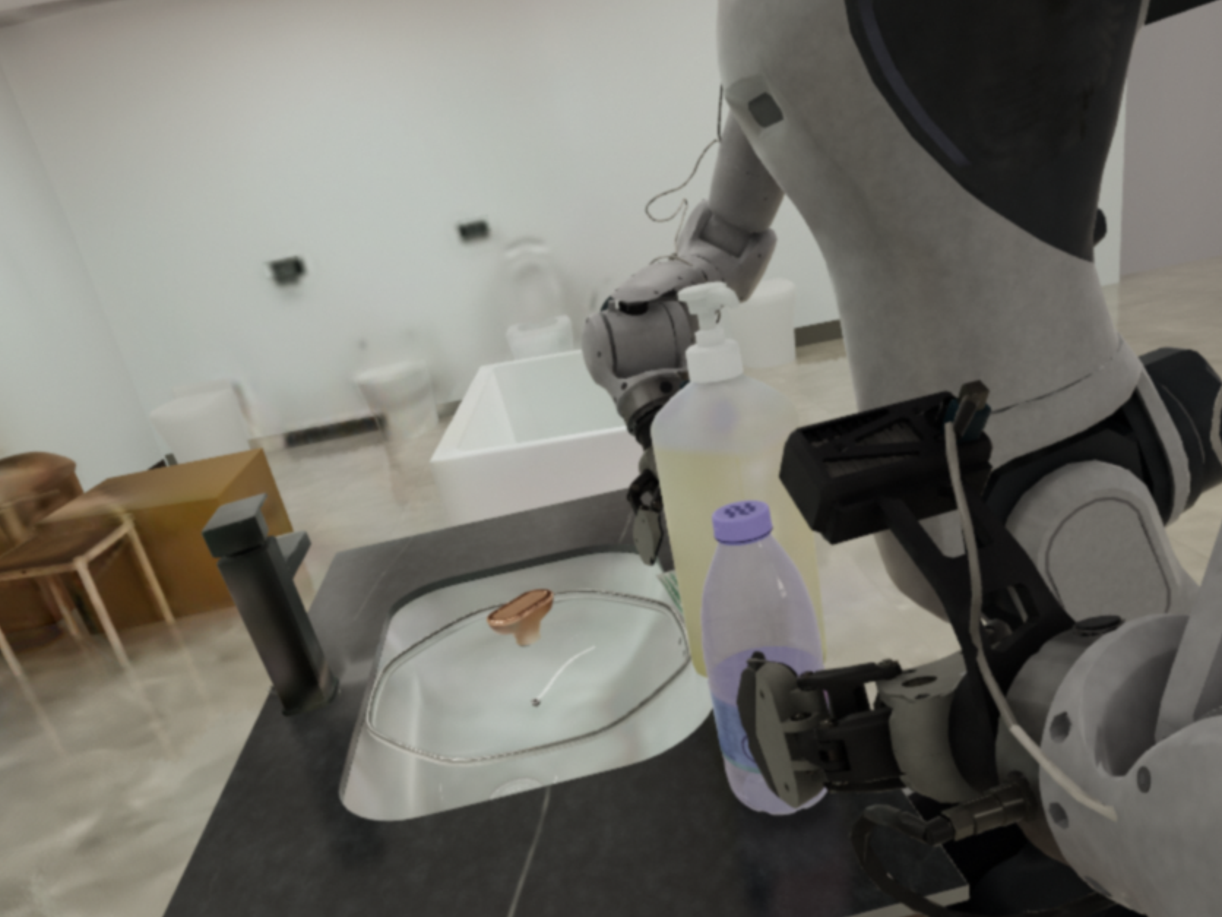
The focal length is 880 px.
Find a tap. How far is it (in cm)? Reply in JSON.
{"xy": [247, 531], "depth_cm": 72.6}
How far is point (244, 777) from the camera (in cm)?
70.5
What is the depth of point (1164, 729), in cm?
21.4
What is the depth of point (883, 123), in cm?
59.3
